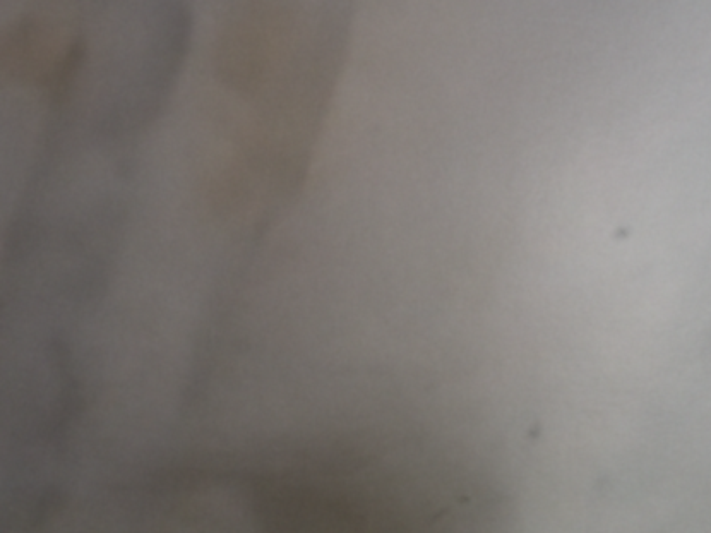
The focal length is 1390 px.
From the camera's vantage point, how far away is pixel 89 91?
0.104 m

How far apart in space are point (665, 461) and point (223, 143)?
0.153 feet

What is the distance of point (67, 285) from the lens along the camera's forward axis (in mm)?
113

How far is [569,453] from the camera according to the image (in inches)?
4.65

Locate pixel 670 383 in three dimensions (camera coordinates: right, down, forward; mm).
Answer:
(26, 10, 114)

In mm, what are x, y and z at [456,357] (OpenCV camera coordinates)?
(8, 7, 114)

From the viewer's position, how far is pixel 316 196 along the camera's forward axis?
10.7 cm

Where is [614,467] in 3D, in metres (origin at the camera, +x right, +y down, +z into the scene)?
(0.022, 0.017, 0.119)

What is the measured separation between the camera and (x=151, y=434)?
0.393 ft

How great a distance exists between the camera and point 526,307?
0.111 m

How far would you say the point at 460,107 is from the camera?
0.103 m

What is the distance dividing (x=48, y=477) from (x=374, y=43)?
0.049m

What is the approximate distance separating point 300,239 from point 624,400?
30 millimetres

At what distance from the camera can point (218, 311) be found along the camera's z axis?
0.113m

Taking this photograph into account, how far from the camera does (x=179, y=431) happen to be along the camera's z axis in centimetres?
12.0
